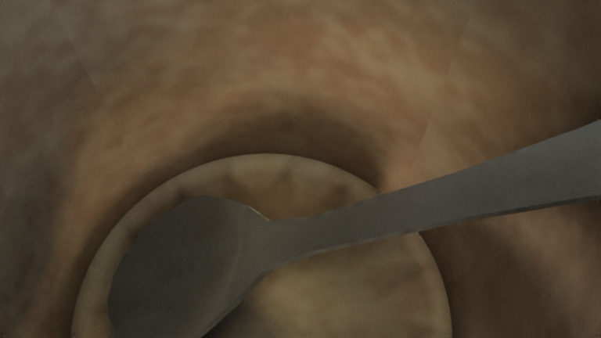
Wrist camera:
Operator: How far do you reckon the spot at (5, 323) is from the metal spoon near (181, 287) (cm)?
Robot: Estimated: 2.6 centimetres.
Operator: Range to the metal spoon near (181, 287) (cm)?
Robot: The depth is 10.1 centimetres.
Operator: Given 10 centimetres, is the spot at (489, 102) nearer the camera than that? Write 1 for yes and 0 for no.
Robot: 1
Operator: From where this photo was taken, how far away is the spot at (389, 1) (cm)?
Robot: 8.3 centimetres, roughly.
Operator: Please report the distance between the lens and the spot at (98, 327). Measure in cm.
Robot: Depth: 10.8 centimetres.
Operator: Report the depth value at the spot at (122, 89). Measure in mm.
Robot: 96 millimetres or so.
